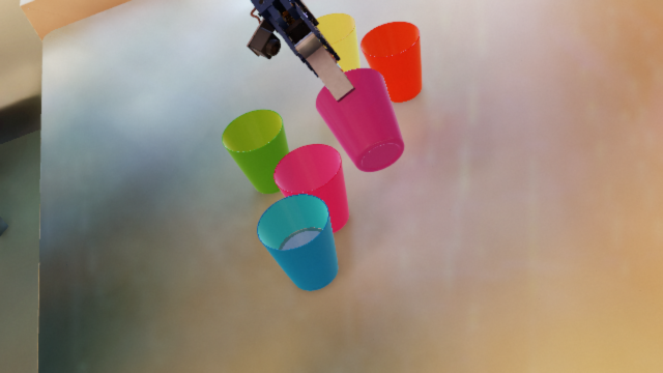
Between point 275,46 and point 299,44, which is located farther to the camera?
point 275,46

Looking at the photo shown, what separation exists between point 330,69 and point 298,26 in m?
0.059

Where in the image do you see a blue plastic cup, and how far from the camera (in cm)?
(309, 262), 76.3 cm

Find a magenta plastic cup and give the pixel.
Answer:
(358, 112)

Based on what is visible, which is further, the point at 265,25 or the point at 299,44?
the point at 265,25

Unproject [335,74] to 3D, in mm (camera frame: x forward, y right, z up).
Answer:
(744, 4, 111)

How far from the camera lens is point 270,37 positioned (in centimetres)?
78.3

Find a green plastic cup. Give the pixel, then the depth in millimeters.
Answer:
[259,155], 878 millimeters

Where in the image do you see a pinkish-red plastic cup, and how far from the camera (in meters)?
(321, 181), 0.878 meters

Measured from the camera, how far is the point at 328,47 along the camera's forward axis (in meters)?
0.773

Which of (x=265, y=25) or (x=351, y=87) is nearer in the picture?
(x=351, y=87)

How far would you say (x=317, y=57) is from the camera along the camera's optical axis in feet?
2.470

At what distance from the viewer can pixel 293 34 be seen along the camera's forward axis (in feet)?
2.518

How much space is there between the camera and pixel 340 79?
741mm

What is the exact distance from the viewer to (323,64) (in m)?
0.749

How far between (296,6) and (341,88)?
94 millimetres

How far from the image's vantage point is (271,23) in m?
0.753

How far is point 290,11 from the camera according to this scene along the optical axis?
0.750 meters

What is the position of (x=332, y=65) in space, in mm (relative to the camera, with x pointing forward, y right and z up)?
(747, 1, 120)

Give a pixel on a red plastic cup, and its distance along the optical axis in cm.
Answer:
[381,45], 99.9 cm

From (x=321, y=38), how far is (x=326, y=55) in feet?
0.060
